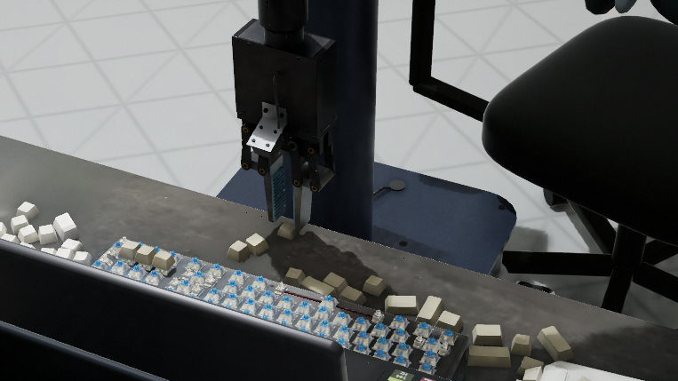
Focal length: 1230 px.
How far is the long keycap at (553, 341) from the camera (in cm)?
116.8
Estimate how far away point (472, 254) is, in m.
1.926
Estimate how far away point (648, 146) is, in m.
1.846
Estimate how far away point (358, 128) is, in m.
1.669
